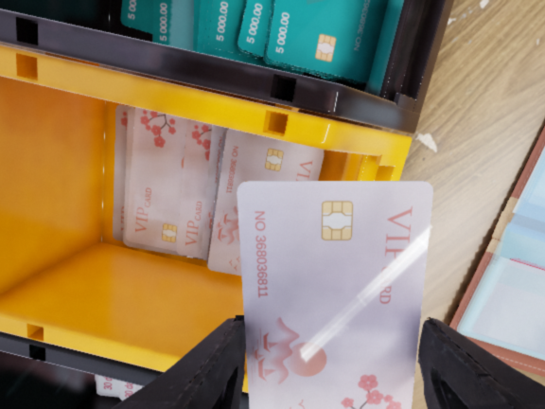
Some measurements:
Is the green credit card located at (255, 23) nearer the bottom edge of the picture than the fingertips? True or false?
False
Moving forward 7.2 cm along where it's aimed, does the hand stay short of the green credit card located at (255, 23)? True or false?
True
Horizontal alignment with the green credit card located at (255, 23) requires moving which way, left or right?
Left
